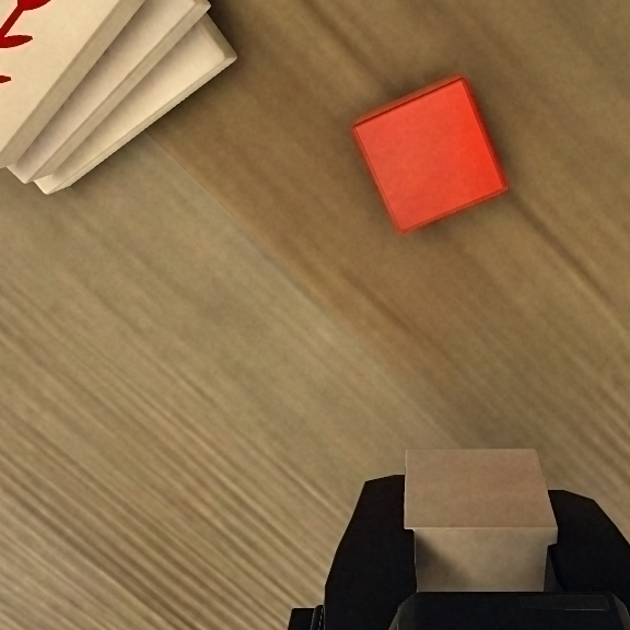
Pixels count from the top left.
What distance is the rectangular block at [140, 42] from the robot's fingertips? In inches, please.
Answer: 5.1
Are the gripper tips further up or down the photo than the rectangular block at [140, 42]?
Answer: down
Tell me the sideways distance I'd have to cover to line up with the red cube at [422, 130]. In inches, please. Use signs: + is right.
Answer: -0.4
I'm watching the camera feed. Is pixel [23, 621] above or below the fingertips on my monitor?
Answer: below
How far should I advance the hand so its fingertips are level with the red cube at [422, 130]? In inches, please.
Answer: 1.7
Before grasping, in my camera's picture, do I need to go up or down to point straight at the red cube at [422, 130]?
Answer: up
